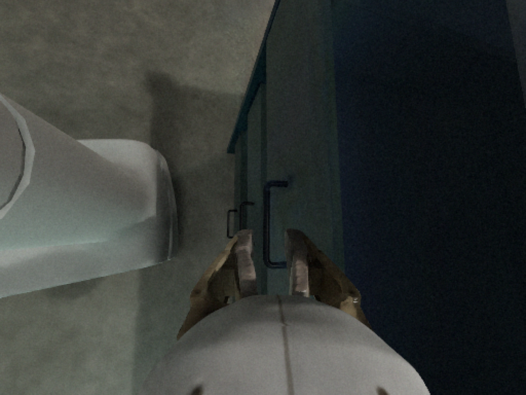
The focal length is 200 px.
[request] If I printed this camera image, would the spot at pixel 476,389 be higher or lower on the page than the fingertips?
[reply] lower
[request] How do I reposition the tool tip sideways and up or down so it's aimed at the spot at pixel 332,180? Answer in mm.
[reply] right 62 mm and up 44 mm
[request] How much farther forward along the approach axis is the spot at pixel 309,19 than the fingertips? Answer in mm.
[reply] around 89 mm
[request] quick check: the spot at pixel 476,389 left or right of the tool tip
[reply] right
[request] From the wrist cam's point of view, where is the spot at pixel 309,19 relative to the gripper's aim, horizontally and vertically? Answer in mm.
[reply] right 40 mm and up 195 mm
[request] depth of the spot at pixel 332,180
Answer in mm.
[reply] around 201 mm
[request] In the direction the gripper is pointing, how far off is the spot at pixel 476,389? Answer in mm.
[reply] around 29 mm
